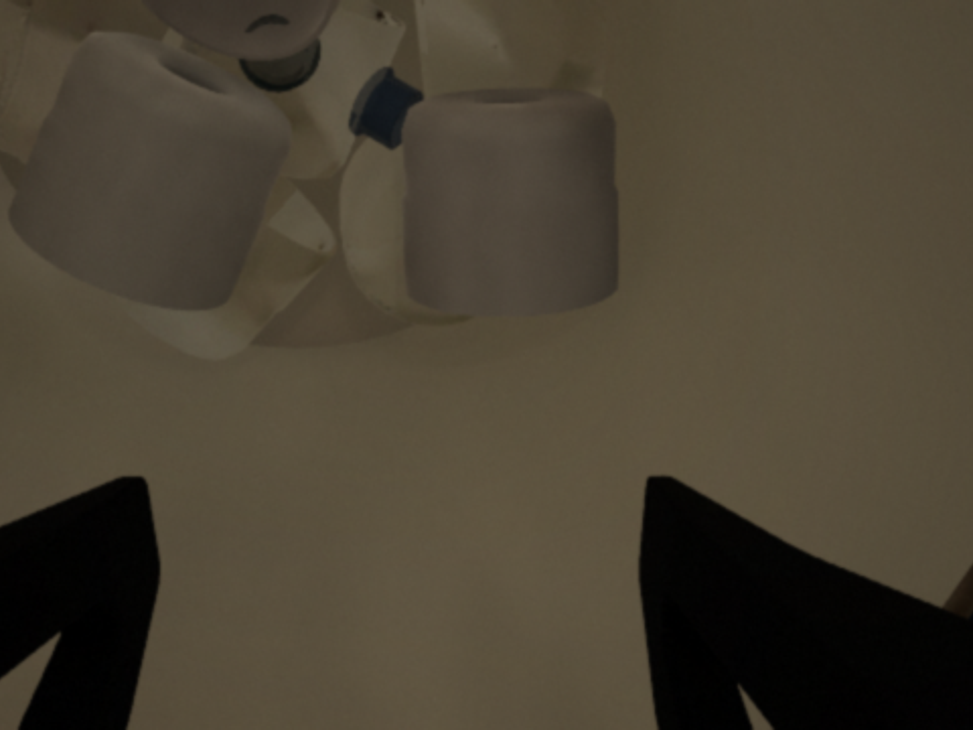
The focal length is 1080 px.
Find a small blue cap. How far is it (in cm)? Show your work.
Pixel: (384, 94)
Edge pixels: (369, 137), (400, 79)
Size in the image = √((400 - 369)² + (137 - 79)²) = 66 px
Real size ≈ 1.9 cm
Depth = focal length · real size / size in the image = 1080 · 1.9 / 66 = 31.1 cm
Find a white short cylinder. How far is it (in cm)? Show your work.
Pixel: (132, 163)
Edge pixels: (40, 129), (263, 218)
Size in the image = √((263 - 40)² + (218 - 129)²) = 240 px
Real size ≈ 5.8 cm
Depth = focal length · real size / size in the image = 1080 · 5.8 / 240 = 26.1 cm
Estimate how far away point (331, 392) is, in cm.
35.8
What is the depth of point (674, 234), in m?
0.279
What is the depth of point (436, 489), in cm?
28.8
